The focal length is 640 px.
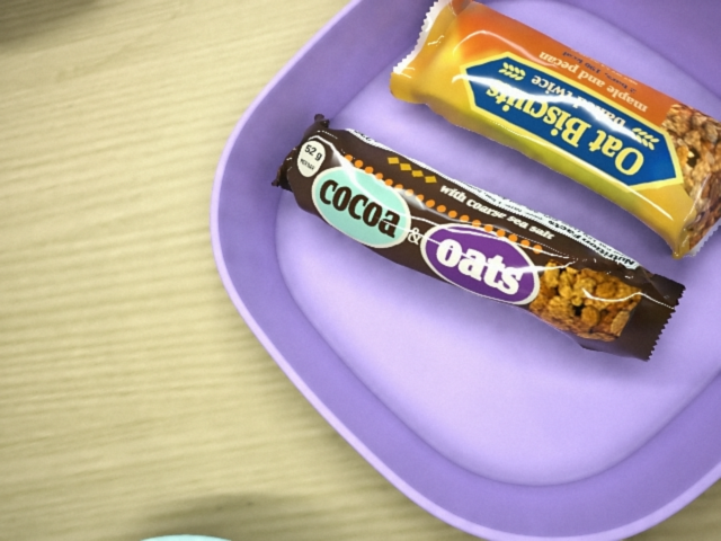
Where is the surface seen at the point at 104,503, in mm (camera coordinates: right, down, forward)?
(-90, 82, 226)

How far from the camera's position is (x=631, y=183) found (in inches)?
7.64

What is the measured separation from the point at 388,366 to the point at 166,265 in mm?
95

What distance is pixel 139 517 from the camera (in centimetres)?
22.2

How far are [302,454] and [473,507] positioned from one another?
0.063 m

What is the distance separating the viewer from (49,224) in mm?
259

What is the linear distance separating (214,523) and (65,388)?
77 millimetres

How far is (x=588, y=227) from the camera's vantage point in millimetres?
217

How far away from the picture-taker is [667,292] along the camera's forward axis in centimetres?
17.4

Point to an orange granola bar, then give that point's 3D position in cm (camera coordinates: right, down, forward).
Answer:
(585, 138), at (7.0, -4.1, 19.9)

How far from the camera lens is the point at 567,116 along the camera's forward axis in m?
0.201

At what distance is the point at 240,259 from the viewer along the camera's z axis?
0.215 m

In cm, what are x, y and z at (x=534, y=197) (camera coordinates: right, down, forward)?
(6.0, -2.5, 22.2)

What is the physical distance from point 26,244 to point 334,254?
128 millimetres

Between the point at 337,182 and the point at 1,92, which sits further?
the point at 1,92

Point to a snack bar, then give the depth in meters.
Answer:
[371,191], 0.202 meters

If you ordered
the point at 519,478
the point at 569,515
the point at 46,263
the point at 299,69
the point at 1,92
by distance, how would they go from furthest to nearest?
the point at 1,92 → the point at 46,263 → the point at 299,69 → the point at 519,478 → the point at 569,515

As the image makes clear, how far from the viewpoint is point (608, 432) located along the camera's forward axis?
0.657 feet
